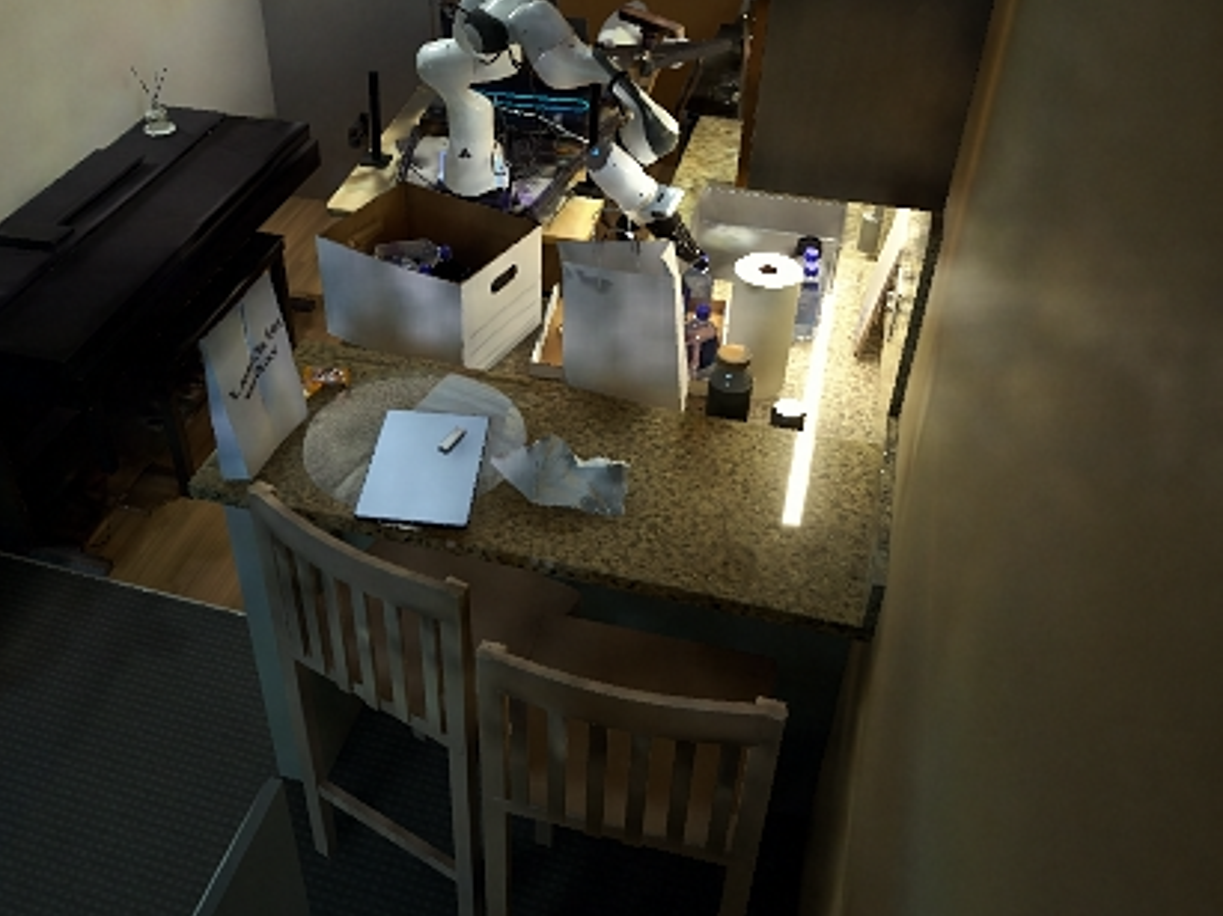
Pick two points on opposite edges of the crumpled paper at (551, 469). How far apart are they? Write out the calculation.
Real size: about 24.5 cm
Endpoints: (488, 459), (627, 483)
Apparent size = sqrt((627 - 488)^2 + (483 - 459)^2) = 141 px
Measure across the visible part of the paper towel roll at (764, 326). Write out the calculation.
Real size: about 12.9 cm
Endpoints: (729, 320), (794, 331)
Apparent size = sqrt((794 - 729)^2 + (331 - 320)^2) = 66 px
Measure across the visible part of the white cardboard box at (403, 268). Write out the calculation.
Real size: about 50.1 cm
Endpoints: (319, 254), (541, 291)
Apparent size = sqrt((541 - 319)^2 + (291 - 254)^2) = 225 px
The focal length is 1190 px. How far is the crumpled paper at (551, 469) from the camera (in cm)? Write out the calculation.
Depth = focal length * real size / apparent size = 1190 * 24.5 / 141 = 206.8 cm
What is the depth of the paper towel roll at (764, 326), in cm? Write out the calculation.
Depth = focal length * real size / apparent size = 1190 * 12.9 / 66 = 232.6 cm
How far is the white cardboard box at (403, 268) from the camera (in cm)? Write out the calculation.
Depth = focal length * real size / apparent size = 1190 * 50.1 / 225 = 265.0 cm
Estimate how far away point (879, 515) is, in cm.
190.1
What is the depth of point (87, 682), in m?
3.017
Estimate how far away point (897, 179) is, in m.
1.930
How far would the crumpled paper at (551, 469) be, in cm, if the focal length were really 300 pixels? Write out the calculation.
Depth = focal length * real size / apparent size = 300 * 24.5 / 141 = 52.1 cm
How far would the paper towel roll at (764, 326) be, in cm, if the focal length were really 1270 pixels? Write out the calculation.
Depth = focal length * real size / apparent size = 1270 * 12.9 / 66 = 248.2 cm
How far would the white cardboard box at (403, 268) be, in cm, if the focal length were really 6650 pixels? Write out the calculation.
Depth = focal length * real size / apparent size = 6650 * 50.1 / 225 = 1480.7 cm
